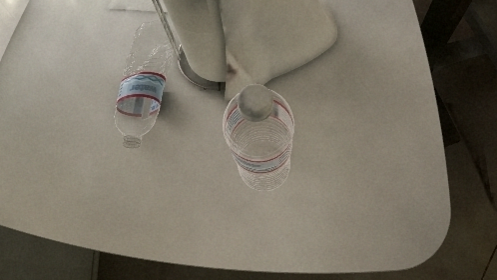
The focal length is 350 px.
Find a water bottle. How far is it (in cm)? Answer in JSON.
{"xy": [267, 157], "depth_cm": 29.4}
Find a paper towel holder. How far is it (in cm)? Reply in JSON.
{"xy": [176, 49], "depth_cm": 49.6}
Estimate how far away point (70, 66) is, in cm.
53.6
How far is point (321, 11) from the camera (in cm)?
46.2
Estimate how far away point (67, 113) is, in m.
0.494
